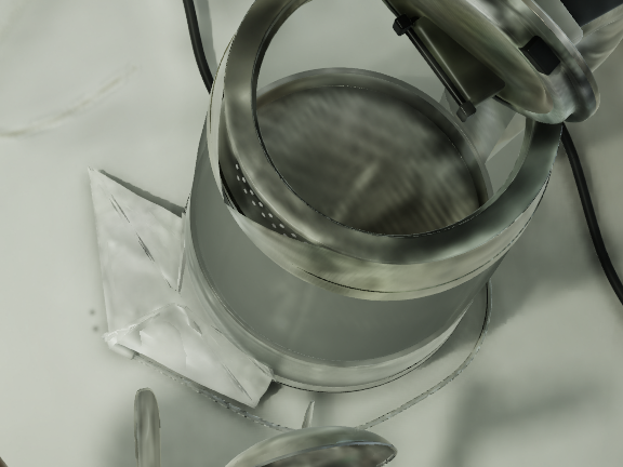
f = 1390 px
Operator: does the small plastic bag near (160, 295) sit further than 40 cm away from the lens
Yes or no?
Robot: yes
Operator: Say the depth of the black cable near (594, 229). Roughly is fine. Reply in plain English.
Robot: The distance from the camera to the black cable near (594, 229) comes out to 74 cm.
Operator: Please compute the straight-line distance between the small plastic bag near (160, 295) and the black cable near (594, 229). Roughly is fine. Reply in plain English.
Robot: The black cable near (594, 229) lies at a distance from the small plastic bag near (160, 295) of about 23 cm.
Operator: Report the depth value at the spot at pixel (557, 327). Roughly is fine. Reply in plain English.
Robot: Measured from the camera, the spot at pixel (557, 327) is 73 cm away.
